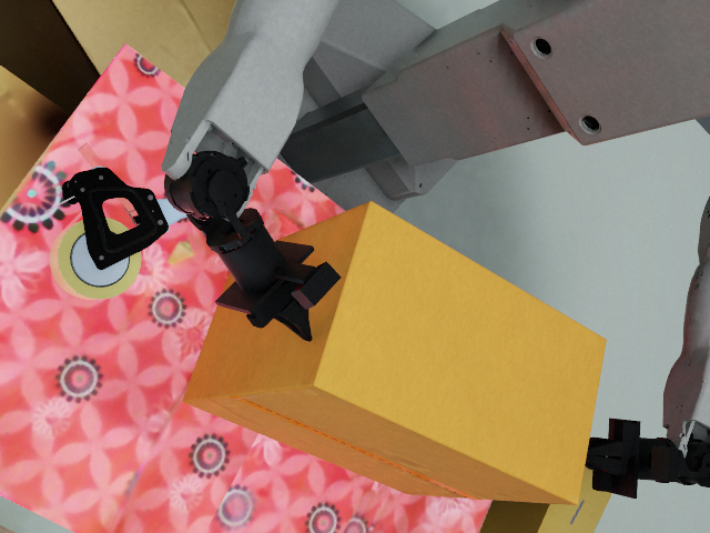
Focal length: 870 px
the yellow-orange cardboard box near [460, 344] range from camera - 1044 mm
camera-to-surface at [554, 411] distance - 1108 mm
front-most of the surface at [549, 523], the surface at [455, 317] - The surface at [455, 317]
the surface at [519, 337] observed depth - 1099 mm
